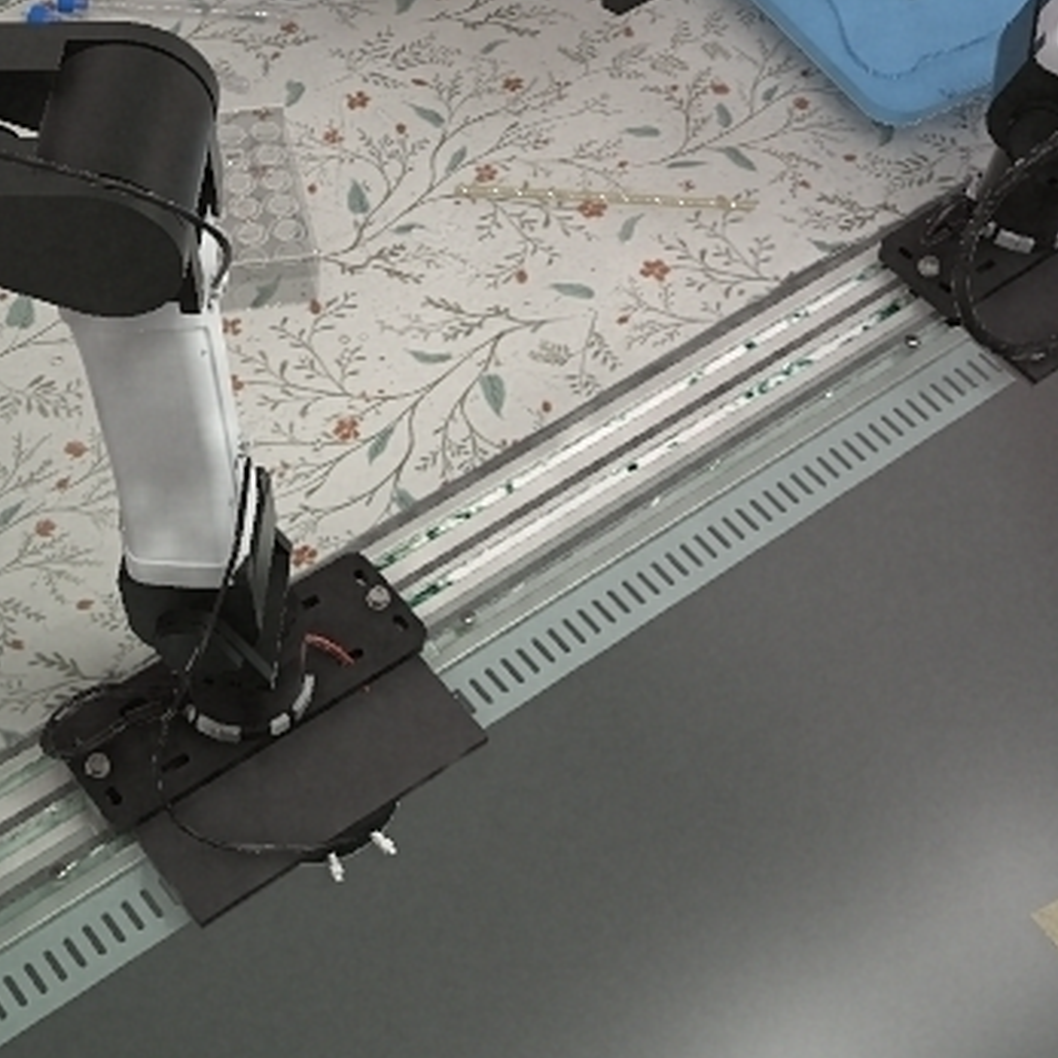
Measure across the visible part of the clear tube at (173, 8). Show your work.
Actual size ≈ 14.8 cm
Edge pixels: (73, 2), (292, 16)
Size in pixels = √((292 - 73)² + (16 - 2)²) = 219 px
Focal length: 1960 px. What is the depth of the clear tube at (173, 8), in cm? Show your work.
Depth = focal length · actual size / size in pixels = 1960 · 14.8 / 219 = 132.5 cm
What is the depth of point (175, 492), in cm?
84.5
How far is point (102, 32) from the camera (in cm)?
72.3
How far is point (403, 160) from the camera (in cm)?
128.2
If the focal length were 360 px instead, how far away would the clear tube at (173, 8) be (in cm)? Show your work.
Depth = focal length · actual size / size in pixels = 360 · 14.8 / 219 = 24.3 cm
